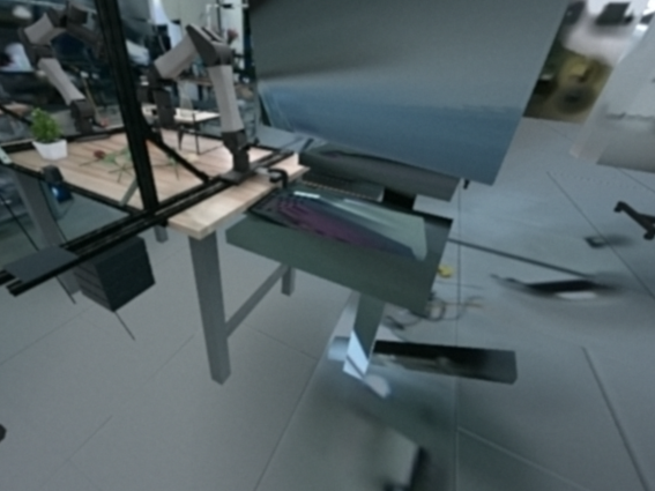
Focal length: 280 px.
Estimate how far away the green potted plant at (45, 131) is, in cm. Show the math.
Physical span ~ 18.2 cm
Edge pixels: (40, 111), (54, 159)
Apparent span = sqrt((54 - 40)**2 + (159 - 111)**2) = 50 px
Depth = focal length * physical span / apparent span = 280 * 18.2 / 50 = 101.9 cm
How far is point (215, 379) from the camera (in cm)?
120.4
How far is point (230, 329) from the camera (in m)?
1.174
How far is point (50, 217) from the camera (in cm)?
138.1
